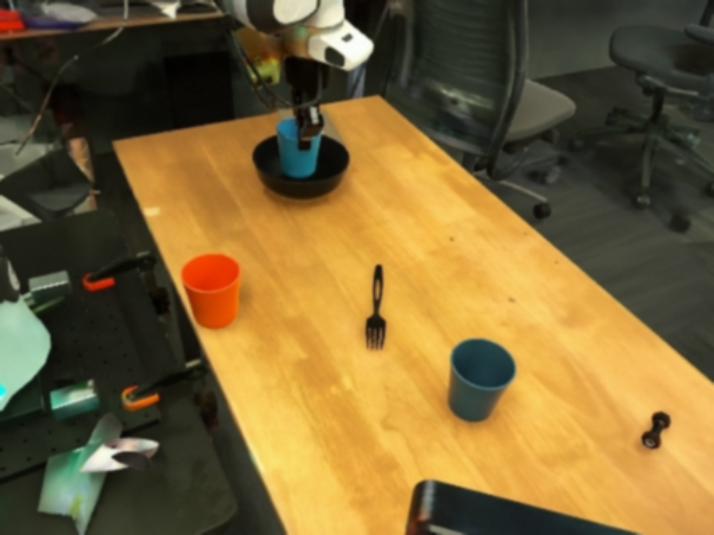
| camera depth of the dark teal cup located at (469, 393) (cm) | 69.8 |
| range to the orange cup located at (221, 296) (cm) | 77.8 |
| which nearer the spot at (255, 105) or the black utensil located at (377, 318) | black utensil located at (377, 318) |
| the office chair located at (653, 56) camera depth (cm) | 235.7 |
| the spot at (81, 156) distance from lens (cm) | 204.6 |
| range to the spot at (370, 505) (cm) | 65.7 |
